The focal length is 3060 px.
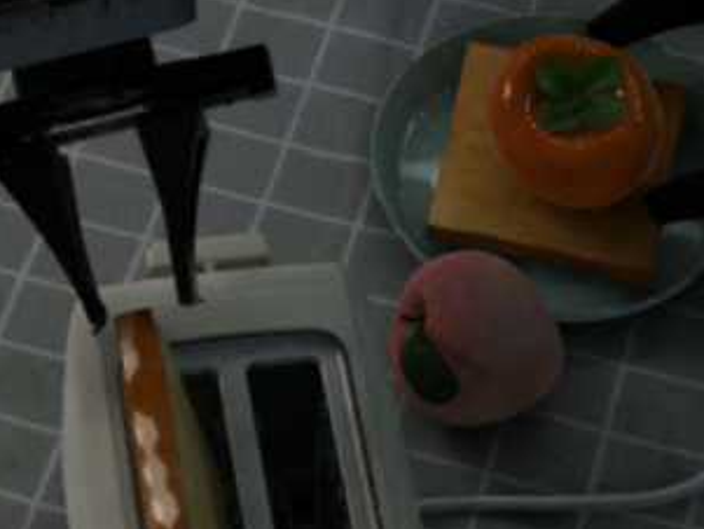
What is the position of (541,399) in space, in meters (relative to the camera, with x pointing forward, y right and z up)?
(1.434, 0.089, -0.063)

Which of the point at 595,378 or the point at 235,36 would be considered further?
the point at 235,36

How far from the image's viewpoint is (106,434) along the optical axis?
1216 mm

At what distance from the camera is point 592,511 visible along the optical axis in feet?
4.592

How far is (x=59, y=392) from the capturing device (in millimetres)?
1423

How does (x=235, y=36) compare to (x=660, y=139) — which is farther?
(x=235, y=36)

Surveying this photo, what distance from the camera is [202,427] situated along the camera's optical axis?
1.285 meters

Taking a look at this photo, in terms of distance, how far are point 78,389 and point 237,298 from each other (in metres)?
0.076

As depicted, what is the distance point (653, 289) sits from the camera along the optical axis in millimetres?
1473

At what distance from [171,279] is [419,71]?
0.979ft

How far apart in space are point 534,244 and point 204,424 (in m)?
0.246

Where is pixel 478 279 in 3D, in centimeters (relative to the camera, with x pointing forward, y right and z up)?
(137.8, 5.7, -0.7)

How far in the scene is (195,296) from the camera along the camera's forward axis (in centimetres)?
119.8

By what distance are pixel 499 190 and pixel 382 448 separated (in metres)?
0.288

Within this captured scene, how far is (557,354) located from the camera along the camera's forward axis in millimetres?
1402

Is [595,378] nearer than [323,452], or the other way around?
[323,452]

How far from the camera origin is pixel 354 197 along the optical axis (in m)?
1.496
